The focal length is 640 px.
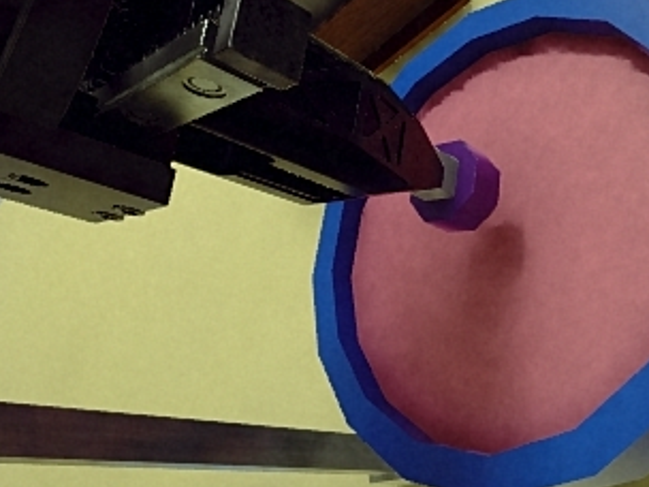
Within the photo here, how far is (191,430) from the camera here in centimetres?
21.3

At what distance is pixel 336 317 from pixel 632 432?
0.117 m

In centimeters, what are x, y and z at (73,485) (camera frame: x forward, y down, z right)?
(56.9, 20.2, -20.6)

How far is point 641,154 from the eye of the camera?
16.7 centimetres

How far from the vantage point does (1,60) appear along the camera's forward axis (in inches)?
3.83

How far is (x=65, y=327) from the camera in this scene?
27.28 inches

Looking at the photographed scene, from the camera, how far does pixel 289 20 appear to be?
0.083 m

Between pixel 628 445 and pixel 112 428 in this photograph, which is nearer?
pixel 628 445

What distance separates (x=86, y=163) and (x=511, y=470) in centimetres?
12.5

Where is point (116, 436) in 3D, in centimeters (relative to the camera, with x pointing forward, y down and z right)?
(19.8, 5.7, -6.0)

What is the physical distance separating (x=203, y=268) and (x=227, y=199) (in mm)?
55

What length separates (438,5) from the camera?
36.0 centimetres

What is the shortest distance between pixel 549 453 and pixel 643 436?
24mm

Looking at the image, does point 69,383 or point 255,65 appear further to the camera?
point 69,383

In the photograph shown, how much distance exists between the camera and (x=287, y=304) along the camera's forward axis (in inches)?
15.89

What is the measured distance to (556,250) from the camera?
0.180 m

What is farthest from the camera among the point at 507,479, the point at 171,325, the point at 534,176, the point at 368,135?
the point at 171,325
